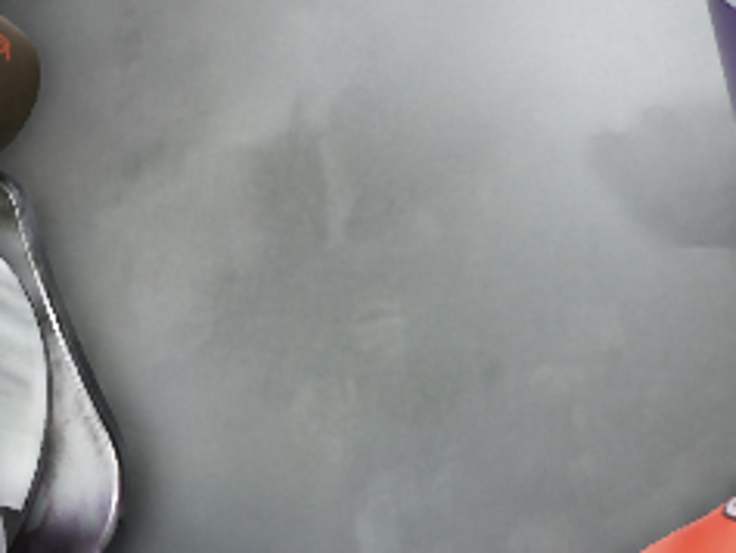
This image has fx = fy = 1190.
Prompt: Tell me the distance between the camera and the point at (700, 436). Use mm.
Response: 327

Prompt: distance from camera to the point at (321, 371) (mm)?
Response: 379

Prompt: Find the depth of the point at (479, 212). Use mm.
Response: 375

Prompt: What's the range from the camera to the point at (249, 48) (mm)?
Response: 429

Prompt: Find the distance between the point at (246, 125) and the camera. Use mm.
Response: 419

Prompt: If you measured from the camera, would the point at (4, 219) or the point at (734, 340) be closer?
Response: point at (734, 340)

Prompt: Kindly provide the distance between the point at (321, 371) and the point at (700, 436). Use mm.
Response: 120

